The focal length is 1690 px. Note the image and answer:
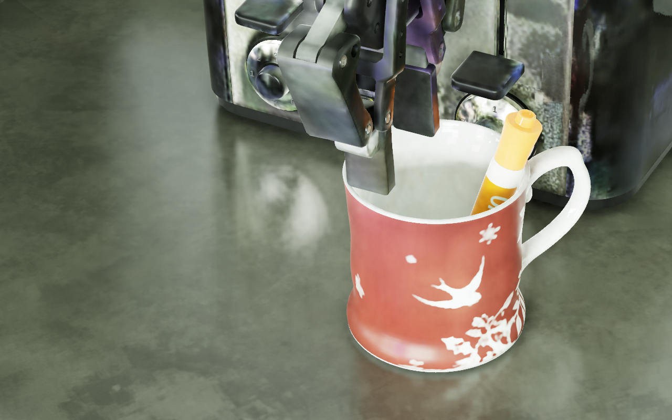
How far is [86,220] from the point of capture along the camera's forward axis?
3.161 feet

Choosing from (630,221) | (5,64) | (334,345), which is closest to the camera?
(334,345)

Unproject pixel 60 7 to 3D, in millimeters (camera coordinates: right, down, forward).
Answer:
(-192, -141, 1179)

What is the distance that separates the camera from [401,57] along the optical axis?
71.0 centimetres

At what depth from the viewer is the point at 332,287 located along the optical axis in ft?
2.966

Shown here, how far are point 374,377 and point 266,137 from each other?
0.770 feet

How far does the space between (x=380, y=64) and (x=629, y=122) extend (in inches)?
9.95

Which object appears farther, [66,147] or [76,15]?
[76,15]

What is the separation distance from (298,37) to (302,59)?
0.011 metres

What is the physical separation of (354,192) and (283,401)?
109 mm

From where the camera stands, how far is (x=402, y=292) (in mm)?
822

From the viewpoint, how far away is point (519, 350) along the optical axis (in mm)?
856

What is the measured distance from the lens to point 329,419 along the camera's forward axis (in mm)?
818

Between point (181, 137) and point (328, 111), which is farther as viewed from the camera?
point (181, 137)

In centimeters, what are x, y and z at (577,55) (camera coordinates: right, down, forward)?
(12.8, -8.1, 89.1)

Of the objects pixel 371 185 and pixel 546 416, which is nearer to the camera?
pixel 371 185

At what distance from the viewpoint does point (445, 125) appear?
0.863 metres

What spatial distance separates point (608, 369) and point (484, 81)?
6.65 inches

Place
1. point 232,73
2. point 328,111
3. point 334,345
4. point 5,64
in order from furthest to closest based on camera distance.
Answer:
point 5,64, point 232,73, point 334,345, point 328,111

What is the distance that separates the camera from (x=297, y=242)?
0.939 meters

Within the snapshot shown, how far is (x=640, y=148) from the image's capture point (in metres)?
0.938

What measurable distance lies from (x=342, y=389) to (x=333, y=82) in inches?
8.55

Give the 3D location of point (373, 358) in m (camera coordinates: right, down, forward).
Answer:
(0.019, 0.075, 0.854)
